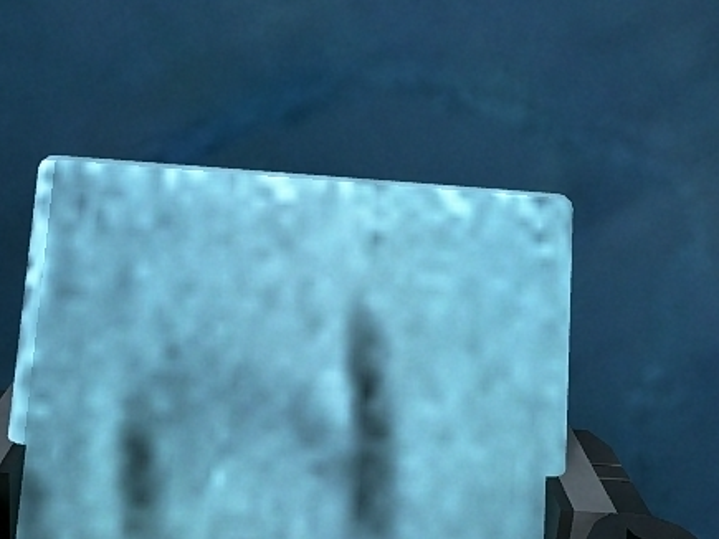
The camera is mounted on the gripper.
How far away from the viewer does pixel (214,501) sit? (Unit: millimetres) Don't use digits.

one hundred twenty-three millimetres

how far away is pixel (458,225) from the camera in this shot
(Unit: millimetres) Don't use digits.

one hundred thirty-one millimetres

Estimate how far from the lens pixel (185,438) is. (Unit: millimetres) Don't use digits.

one hundred twenty-four millimetres

